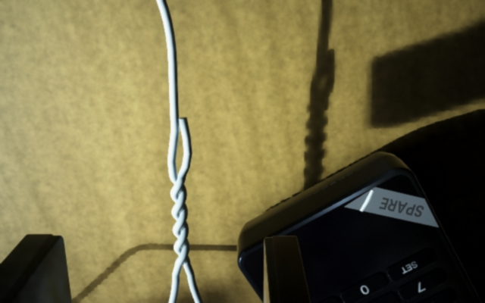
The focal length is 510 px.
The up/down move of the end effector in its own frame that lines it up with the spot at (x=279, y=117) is 1.7 centimetres up.
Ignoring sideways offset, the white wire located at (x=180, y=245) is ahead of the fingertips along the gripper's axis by 2.8 centimetres.
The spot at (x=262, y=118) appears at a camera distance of 15.4 centimetres.
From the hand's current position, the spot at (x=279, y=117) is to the right.
